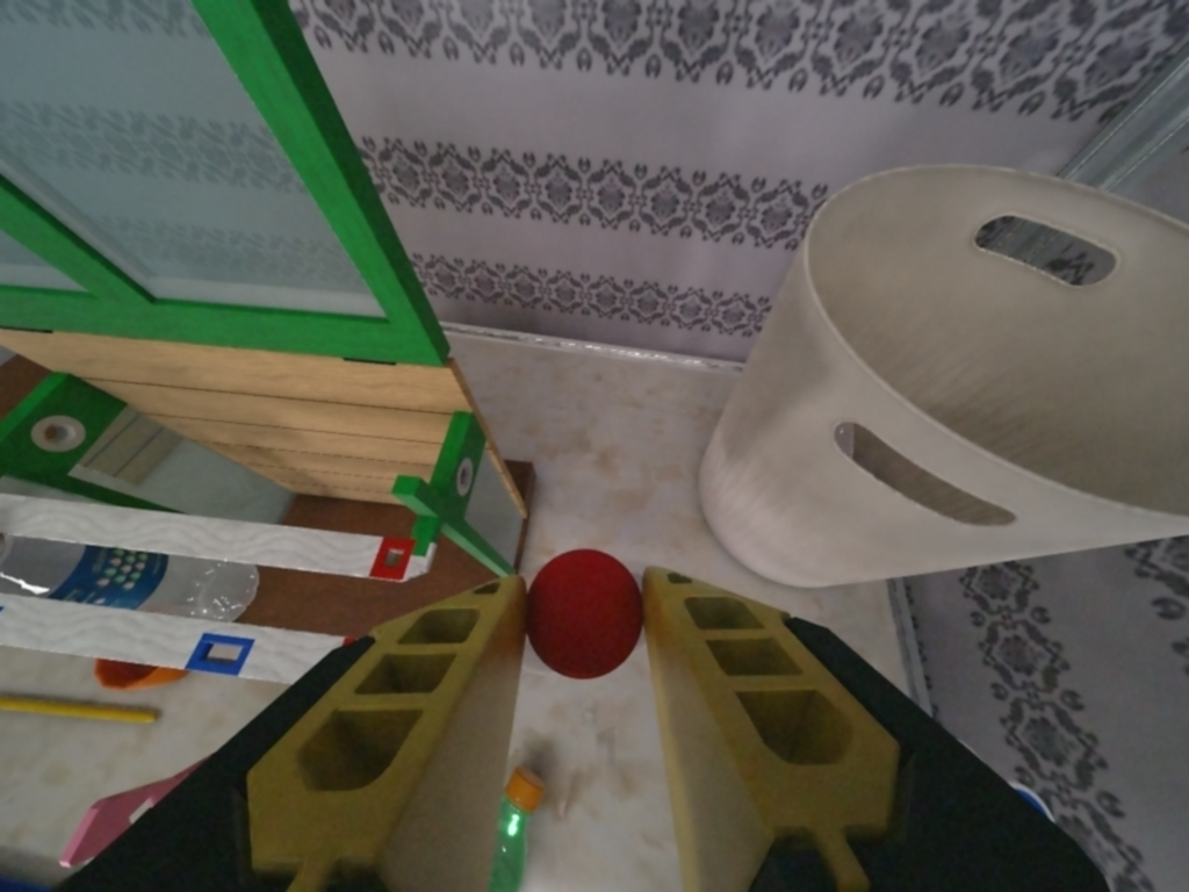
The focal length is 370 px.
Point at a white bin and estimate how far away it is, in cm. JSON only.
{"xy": [1056, 374], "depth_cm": 29.2}
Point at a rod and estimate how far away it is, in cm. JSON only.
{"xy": [149, 716], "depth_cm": 34.0}
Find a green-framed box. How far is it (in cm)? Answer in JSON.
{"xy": [339, 553], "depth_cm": 19.2}
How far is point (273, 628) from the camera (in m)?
0.175
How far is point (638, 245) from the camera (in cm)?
44.6
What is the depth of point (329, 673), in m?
0.054
